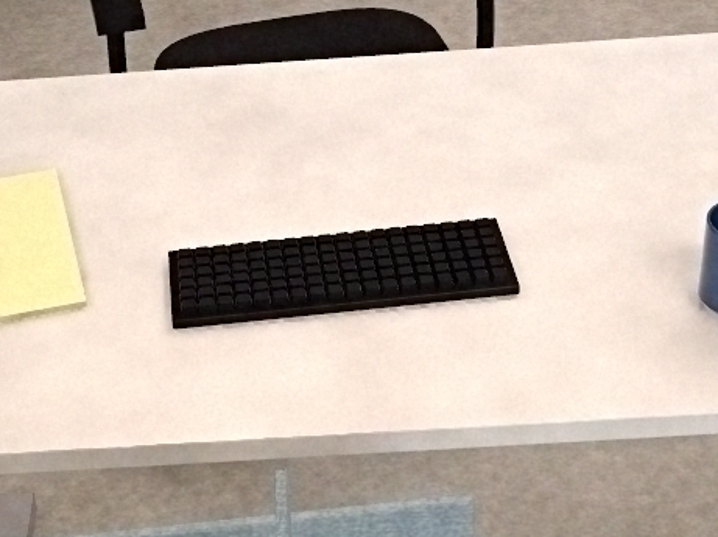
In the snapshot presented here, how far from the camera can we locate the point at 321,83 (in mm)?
2062

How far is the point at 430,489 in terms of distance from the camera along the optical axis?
8.147ft

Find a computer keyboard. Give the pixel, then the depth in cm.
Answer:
(468,268), 169.3 cm

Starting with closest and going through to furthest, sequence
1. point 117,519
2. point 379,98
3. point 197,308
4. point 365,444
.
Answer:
1. point 365,444
2. point 197,308
3. point 379,98
4. point 117,519

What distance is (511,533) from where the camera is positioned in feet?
7.872

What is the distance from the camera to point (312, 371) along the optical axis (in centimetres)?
158.0

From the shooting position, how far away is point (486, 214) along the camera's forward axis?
1.800m

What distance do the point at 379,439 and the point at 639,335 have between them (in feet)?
0.962

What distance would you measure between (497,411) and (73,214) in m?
0.588

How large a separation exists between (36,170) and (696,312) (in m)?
0.793

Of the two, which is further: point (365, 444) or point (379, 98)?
point (379, 98)

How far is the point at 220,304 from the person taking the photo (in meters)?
1.644

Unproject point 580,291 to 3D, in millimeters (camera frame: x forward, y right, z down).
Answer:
(1673, 227, 25)

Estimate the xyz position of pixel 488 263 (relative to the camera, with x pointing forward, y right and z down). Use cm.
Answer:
(169.1, 13.4, -0.4)

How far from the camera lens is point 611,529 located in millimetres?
2399

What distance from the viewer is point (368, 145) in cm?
193.1

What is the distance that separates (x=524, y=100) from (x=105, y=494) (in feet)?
3.144

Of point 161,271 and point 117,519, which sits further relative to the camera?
point 117,519
